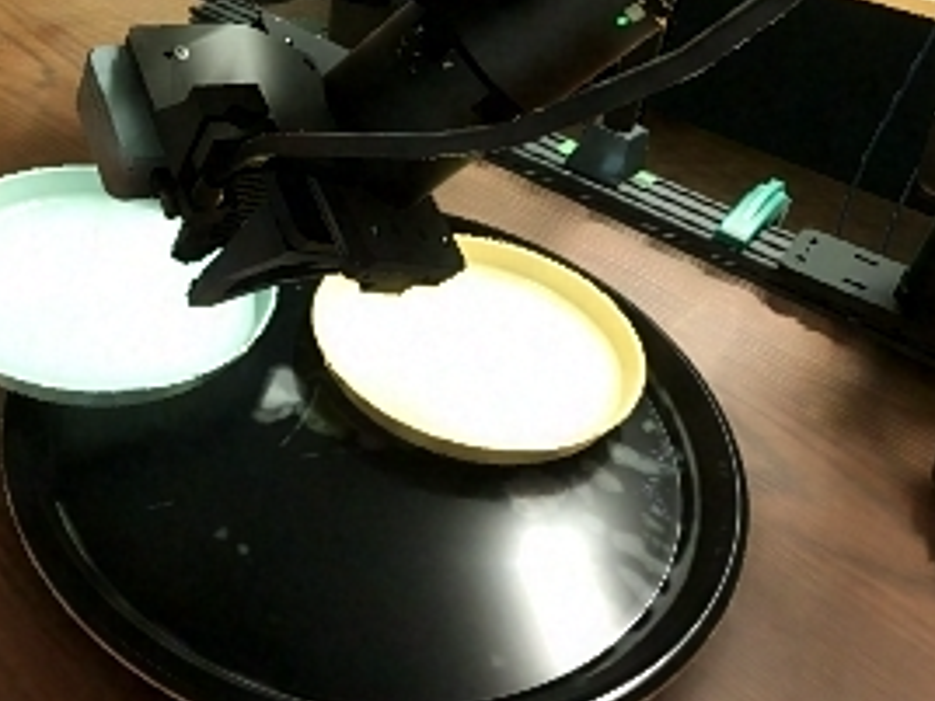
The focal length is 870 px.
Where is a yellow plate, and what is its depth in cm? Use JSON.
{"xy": [525, 315], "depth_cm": 53.4}
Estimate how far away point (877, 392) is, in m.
0.524
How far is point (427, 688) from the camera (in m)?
0.332
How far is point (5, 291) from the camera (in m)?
0.456
